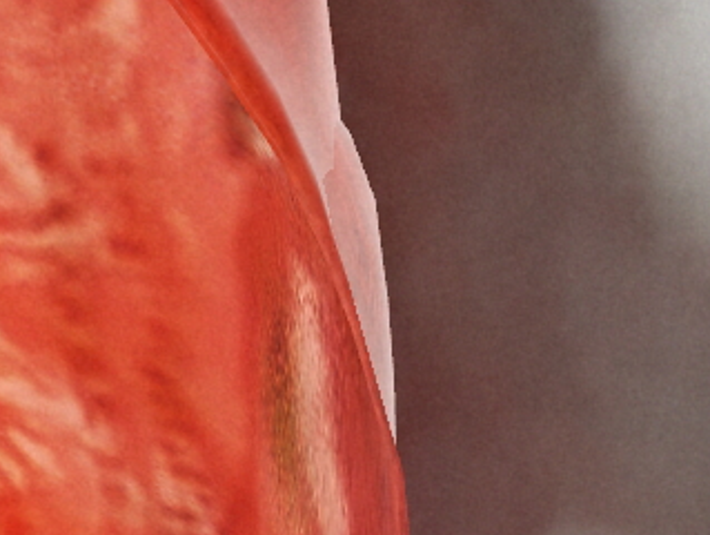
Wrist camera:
distance point column 457, row 413 and point column 693, row 355
(A) 38 mm (B) 26 mm
A
Judging from the image, how far is point column 81, row 170 from point column 421, row 380?
(A) 136 mm (B) 65 mm
B
Which has the larger distance to the camera, point column 421, row 380 or point column 288, row 400?
(A) point column 288, row 400 (B) point column 421, row 380
B
How far back from the lens is point column 190, row 458?
(A) 108 mm (B) 276 mm (C) 173 mm (D) 442 mm
C
So is point column 693, row 355 further from the camera than 60 mm, would you say?
(A) No (B) Yes
B
